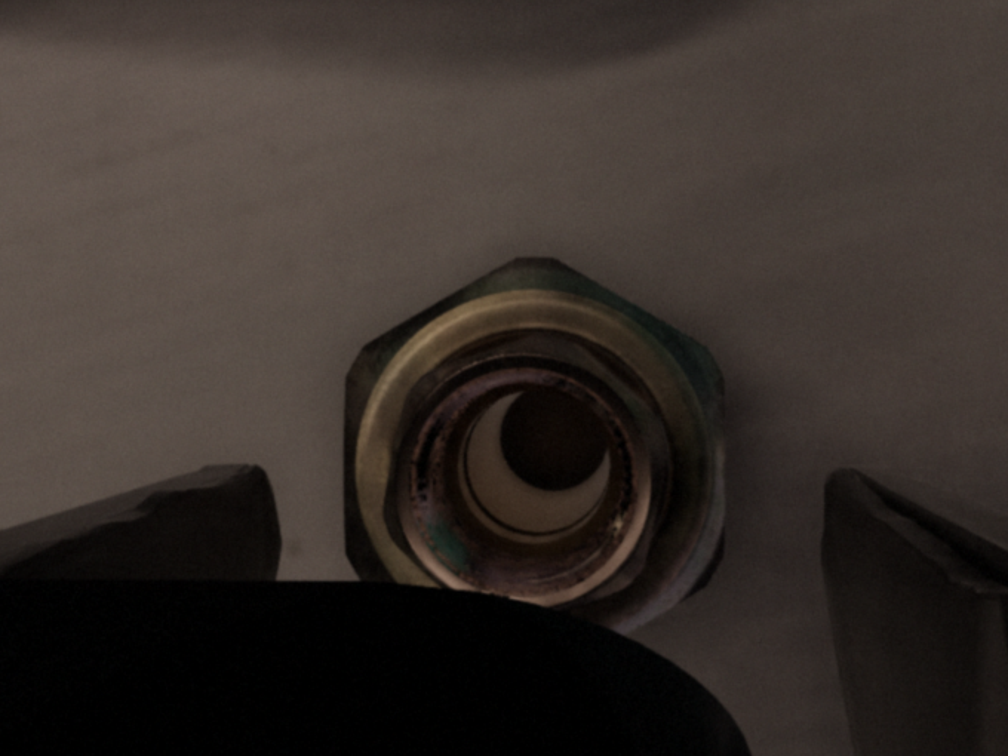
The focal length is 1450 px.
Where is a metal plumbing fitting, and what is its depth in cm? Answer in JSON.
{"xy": [435, 393], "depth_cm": 13.7}
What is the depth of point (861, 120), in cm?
18.8
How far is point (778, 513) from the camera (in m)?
0.188
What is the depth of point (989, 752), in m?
0.084
